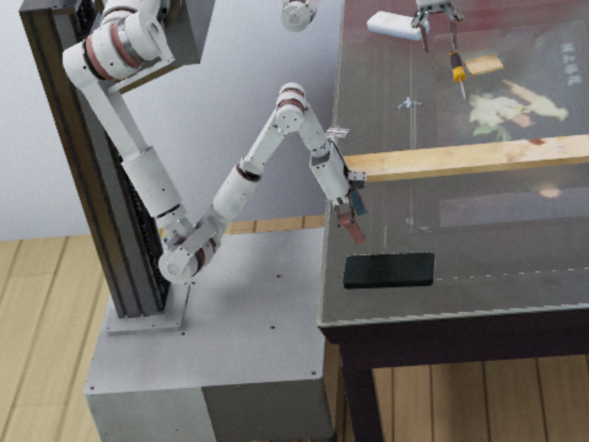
**how far is it the black rectangular slab at (389, 267) to the white power bank at (396, 23)**
0.92 metres.

**Which one is closer up, the black rectangular slab at (389, 267) or the small light wooden block at (470, 65)?**
The black rectangular slab.

**Where along the depth axis is the white power bank at (396, 23), counting from the camera?**
3.12 metres.

**Order the spot at (292, 49) and the long light wooden plank at (464, 155) by distance to the camera: which is closest?**
The long light wooden plank at (464, 155).

